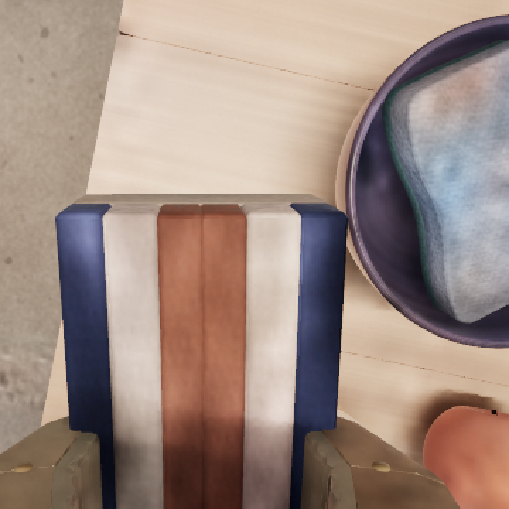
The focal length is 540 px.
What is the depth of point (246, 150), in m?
0.306
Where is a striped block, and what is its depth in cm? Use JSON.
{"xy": [178, 310], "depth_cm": 10.7}
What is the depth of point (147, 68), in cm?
30.0
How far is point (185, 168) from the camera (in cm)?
30.7
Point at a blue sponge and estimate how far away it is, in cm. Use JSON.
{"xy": [443, 120], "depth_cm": 21.7}
